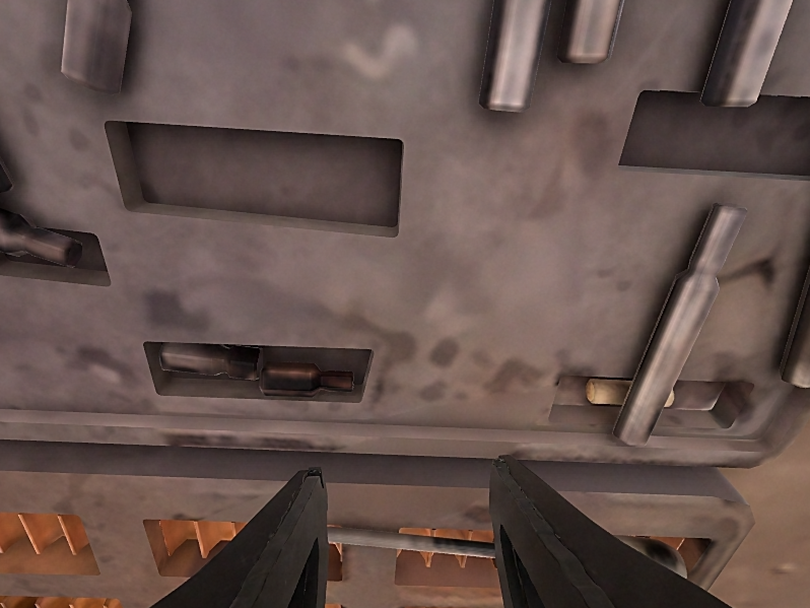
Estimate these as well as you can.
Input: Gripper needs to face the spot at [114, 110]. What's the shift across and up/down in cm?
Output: 6.5 centimeters left; 7.1 centimeters up
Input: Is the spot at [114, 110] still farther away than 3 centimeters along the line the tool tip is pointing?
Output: yep
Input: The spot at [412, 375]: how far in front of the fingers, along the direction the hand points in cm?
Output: 4.7 centimeters
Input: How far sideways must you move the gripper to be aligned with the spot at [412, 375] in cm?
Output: 0.4 centimeters right
